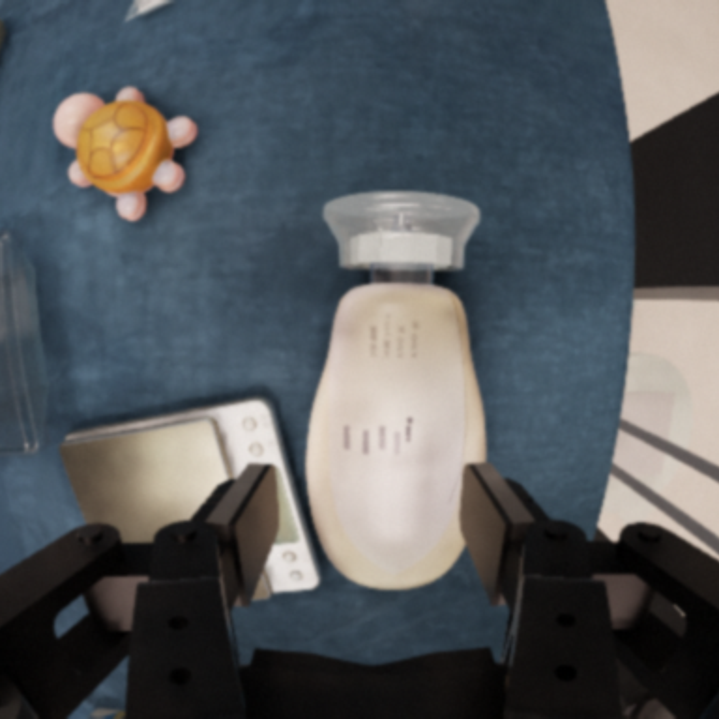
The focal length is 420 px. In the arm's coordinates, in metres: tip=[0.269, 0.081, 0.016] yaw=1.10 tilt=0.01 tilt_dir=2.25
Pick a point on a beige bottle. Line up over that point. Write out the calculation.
Beige bottle: at (392, 461)
Going straight down, the gripper lands at: (368, 460)
Error right in the image ≈ 0.008 m
Error up in the image ≈ 0.001 m
Image right, in the arm's axes = (cos(yaw), sin(yaw)) = (cos(1.10), sin(1.10)) = (0.454, 0.891)
Image up, in the arm's axes = (-sin(yaw), cos(yaw)) = (-0.891, 0.454)
Move = error right × image right + error up × image up = 0.008 × (0.454, 0.891) + 0.001 × (-0.891, 0.454) = (0.003, 0.008) m
New position = tip + move = (0.269, 0.081) + (0.003, 0.008) = (0.272, 0.089) m
Length of the move = √(0.003² + 0.008²) = 0.009 m
Lined up before moving (within 0.02 m)? 0.009 < 0.02, so yes
